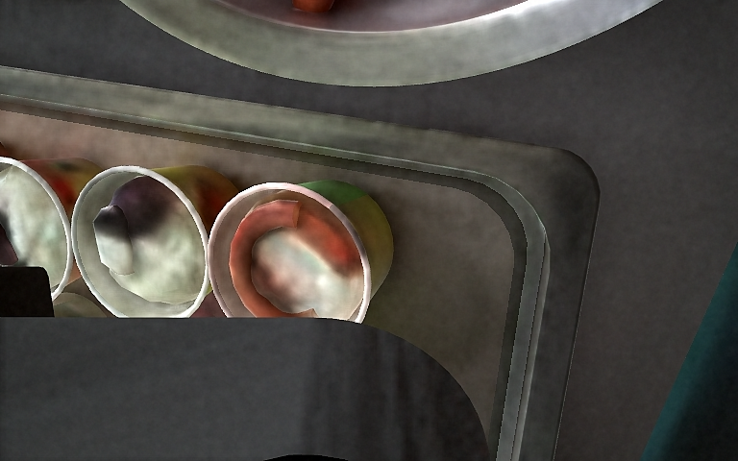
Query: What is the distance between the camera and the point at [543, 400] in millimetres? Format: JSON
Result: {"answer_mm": 316}
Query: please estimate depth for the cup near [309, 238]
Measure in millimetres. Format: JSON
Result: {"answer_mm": 357}
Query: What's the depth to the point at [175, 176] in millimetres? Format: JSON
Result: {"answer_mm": 394}
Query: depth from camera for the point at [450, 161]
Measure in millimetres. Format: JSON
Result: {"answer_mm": 305}
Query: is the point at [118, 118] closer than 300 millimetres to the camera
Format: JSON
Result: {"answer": false}
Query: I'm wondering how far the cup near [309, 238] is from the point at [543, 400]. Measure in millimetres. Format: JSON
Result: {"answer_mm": 129}
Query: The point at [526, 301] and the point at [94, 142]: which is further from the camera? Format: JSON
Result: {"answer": "point at [94, 142]"}
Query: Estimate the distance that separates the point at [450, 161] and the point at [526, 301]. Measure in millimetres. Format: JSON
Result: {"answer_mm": 106}
